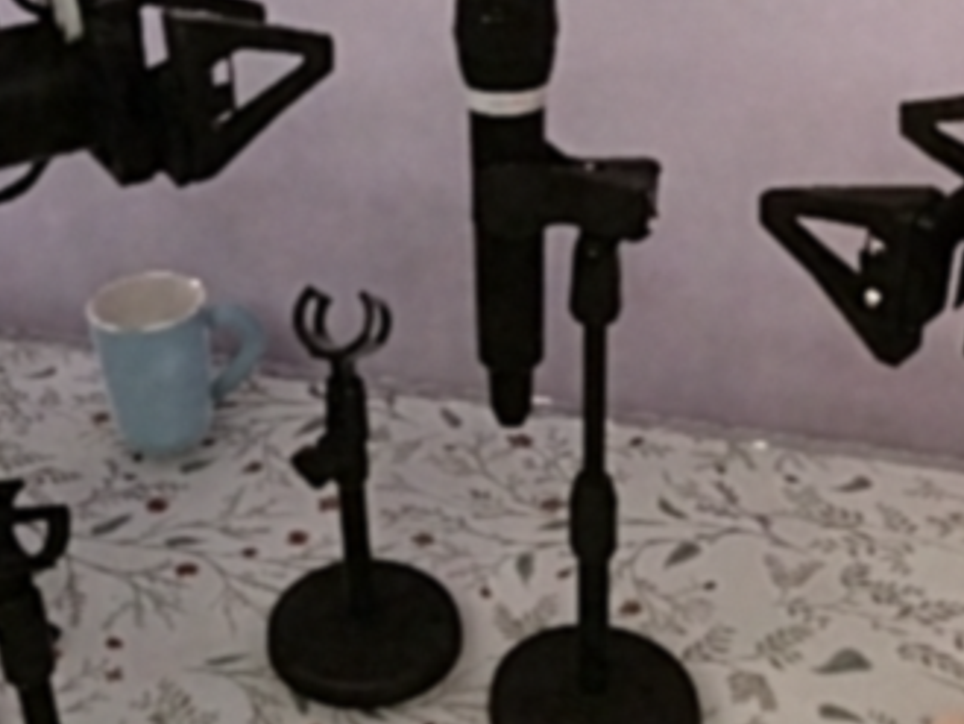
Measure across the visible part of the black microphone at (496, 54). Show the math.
True span ≈ 4.2 cm
Opposite edges: (457, 54), (555, 54)
Span in pixels = 555 - 457 = 98 px
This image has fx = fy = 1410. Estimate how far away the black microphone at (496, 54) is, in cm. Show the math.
Distance from the camera = focal length * true span / span in pixels = 1410 * 4.2 / 98 = 60.4 cm
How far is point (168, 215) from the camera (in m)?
1.107
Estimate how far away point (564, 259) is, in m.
0.986
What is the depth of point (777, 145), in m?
0.890
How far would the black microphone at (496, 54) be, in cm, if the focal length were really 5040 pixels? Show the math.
Distance from the camera = focal length * true span / span in pixels = 5040 * 4.2 / 98 = 216.0 cm
